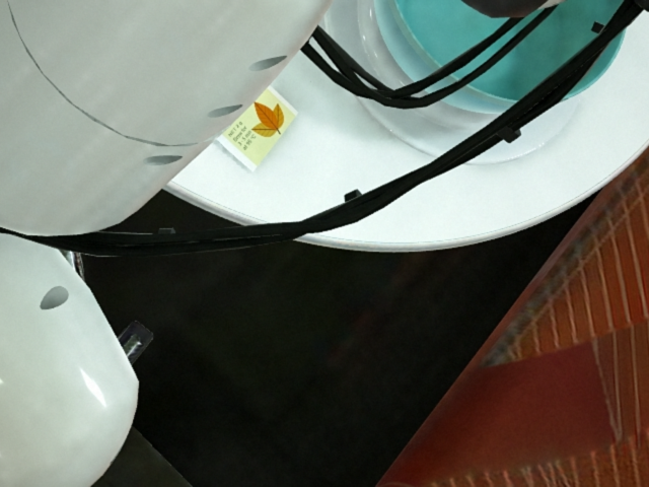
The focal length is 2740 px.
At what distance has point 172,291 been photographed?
249.3 cm

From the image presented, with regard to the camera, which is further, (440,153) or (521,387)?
(521,387)

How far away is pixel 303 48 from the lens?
4.793 ft

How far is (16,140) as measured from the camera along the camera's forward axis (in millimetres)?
1029

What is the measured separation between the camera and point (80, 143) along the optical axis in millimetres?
1020

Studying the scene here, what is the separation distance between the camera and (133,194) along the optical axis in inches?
41.59

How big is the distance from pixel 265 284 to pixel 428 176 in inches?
58.78

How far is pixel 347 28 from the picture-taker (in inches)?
69.48

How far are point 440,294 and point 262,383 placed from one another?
0.695ft

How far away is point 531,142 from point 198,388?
2.462 feet

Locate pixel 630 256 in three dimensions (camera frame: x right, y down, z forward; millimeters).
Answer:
(237, 10, 2119)

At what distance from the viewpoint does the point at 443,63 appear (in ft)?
5.815

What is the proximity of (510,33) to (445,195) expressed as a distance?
12.3 cm

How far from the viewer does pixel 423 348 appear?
101.42 inches

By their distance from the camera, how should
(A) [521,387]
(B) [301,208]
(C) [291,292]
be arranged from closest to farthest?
(B) [301,208] < (A) [521,387] < (C) [291,292]

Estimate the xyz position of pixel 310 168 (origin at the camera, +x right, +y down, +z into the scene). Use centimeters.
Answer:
(-0.9, -4.7, 172.6)

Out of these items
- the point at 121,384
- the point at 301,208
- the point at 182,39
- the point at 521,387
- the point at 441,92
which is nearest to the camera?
the point at 182,39

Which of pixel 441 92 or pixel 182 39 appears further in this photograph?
pixel 441 92

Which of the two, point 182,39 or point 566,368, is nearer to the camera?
point 182,39

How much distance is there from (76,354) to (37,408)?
29 mm

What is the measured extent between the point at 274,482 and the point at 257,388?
8.9 centimetres

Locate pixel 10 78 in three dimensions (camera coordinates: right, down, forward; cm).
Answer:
(-11.7, -6.1, 101.7)

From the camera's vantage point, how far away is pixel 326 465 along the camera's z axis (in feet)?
8.192
